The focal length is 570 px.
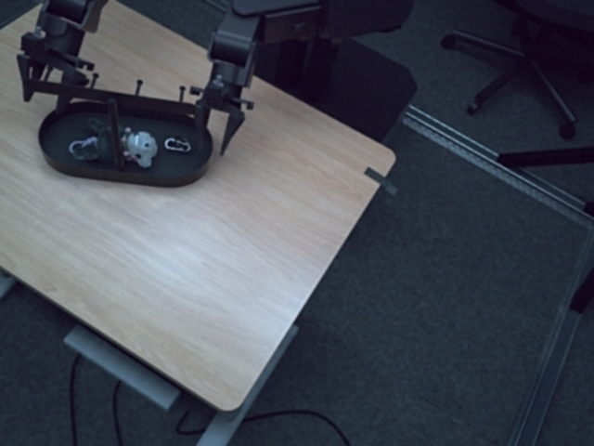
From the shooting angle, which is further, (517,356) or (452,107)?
(452,107)

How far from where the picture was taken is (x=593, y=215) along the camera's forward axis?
1.898 m

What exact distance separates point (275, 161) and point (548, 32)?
1.520 m

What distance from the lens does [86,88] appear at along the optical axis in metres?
0.827

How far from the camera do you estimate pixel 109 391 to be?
4.614ft

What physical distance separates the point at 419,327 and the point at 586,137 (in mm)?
1135

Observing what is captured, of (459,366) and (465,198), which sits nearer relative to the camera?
(459,366)

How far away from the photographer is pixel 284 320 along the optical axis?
0.894m

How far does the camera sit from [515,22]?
2.449m

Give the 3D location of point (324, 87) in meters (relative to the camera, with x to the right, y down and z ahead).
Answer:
(0.082, -0.405, 1.714)

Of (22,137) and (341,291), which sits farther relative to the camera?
(341,291)

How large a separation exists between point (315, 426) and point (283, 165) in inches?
28.70

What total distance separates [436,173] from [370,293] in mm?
550

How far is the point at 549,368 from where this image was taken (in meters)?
1.577

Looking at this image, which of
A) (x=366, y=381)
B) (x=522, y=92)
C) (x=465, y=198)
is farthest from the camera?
(x=522, y=92)

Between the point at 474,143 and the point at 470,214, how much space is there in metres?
0.280

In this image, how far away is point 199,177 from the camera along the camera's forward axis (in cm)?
100.4

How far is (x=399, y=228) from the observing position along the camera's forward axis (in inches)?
71.62

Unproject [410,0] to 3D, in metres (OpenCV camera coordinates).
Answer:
(0.200, -0.392, 1.006)

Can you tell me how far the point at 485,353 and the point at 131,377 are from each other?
97.1 cm

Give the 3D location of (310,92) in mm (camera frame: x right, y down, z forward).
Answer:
(40, -386, 1688)

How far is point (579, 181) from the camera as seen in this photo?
2.060 meters

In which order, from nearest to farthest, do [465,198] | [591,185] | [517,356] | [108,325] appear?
[108,325] < [517,356] < [465,198] < [591,185]
